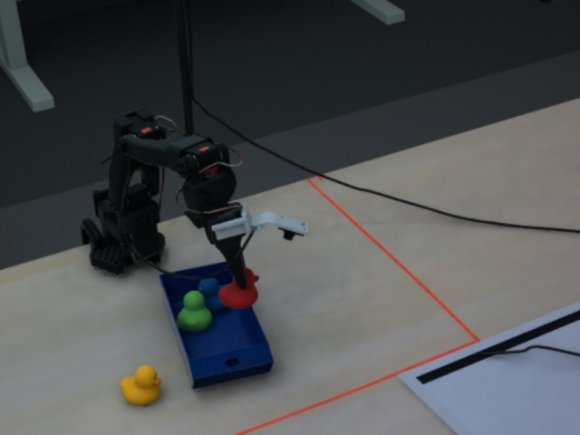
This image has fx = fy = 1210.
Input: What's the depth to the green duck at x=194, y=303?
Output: The z-distance from the camera to the green duck at x=194, y=303 is 1.57 m.
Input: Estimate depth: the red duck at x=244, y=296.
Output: From where the picture was taken, the red duck at x=244, y=296 is about 1.48 m away.
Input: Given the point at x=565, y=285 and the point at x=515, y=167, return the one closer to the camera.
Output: The nearer to the camera, of the point at x=565, y=285 and the point at x=515, y=167, is the point at x=565, y=285.
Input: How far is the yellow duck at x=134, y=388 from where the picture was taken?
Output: The distance between the lens and the yellow duck at x=134, y=388 is 1.45 m.
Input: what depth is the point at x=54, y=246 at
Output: Along the camera's viewing axis, the point at x=54, y=246 is 3.18 m out.
